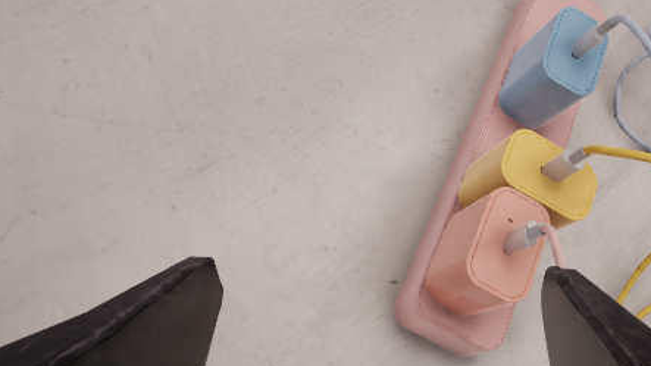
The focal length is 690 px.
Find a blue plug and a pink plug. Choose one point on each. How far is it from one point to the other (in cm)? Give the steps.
Blue plug: pixel (537, 91), depth ≈ 30.8 cm
Pink plug: pixel (478, 260), depth ≈ 25.4 cm
Gap across the image ≈ 7.4 cm
Depth gap = 30.8 - 25.4 = 5.4 cm
Distance = sqrt(gap across the image^2 + depth gap^2) = sqrt(7.4^2 + 5.4^2) = 9.2 cm
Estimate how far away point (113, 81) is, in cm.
30.1
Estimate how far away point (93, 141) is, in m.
0.289
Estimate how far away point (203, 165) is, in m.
0.302
